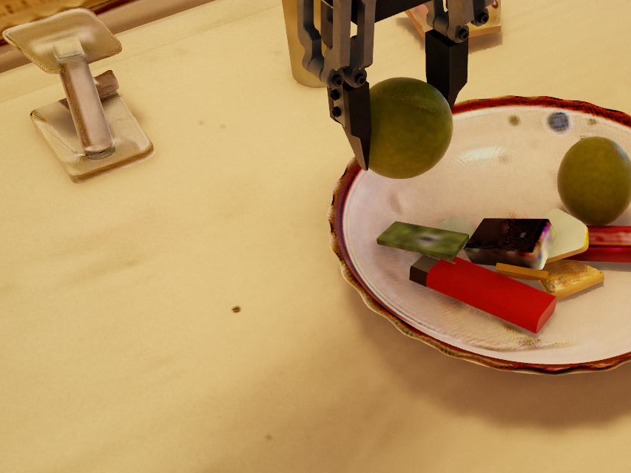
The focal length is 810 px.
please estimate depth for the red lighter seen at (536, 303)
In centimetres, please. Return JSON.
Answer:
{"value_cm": 42.8}
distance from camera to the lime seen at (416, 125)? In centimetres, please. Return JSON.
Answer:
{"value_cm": 40.2}
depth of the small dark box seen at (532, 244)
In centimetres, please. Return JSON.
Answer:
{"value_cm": 43.9}
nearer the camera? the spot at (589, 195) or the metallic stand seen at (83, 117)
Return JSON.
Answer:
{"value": "spot at (589, 195)"}
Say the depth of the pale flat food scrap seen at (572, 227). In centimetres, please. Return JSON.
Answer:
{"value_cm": 45.2}
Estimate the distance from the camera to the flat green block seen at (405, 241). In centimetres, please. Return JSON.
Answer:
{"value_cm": 47.4}
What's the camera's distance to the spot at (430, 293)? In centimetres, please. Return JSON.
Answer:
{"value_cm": 45.9}
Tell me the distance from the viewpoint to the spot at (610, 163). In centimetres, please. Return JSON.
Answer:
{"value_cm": 45.2}
